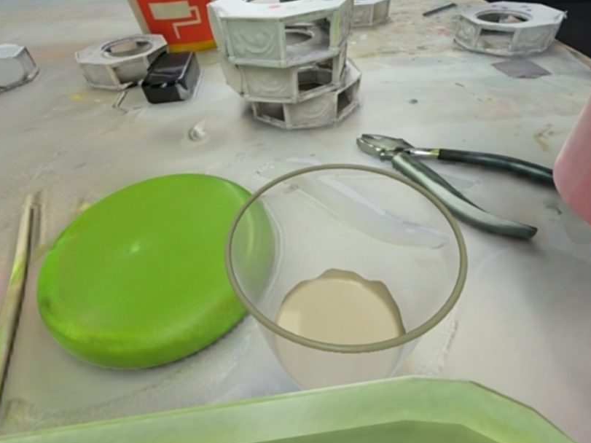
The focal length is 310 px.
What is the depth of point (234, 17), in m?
0.227
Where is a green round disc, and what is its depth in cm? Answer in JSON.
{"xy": [98, 291], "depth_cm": 16.9}
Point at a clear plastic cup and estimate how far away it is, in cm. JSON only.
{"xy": [350, 308], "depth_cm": 17.3}
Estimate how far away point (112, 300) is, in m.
0.164
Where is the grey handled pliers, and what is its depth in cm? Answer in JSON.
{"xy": [459, 202], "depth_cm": 21.1}
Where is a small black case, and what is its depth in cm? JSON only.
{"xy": [160, 87], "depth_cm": 36.1}
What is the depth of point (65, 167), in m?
0.294
